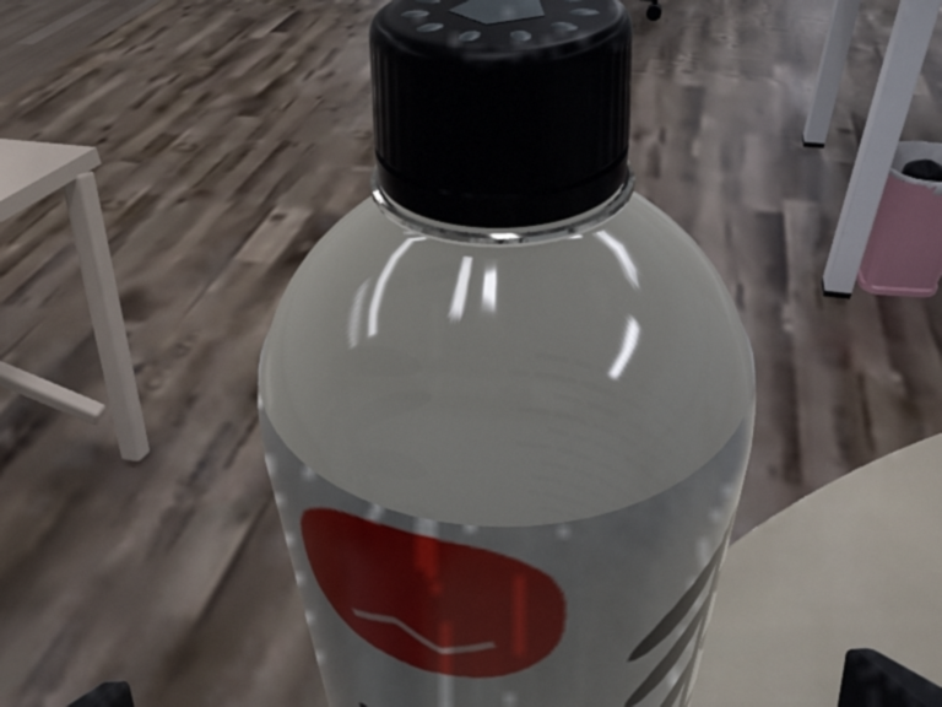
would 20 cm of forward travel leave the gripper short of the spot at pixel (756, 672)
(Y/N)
N

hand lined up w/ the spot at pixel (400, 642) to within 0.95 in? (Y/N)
Y

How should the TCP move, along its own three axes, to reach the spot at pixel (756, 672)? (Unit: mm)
91 mm right; 117 mm down; 135 mm forward

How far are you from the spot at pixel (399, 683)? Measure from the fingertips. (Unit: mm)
18 mm

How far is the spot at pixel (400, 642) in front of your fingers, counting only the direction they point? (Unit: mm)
8 mm

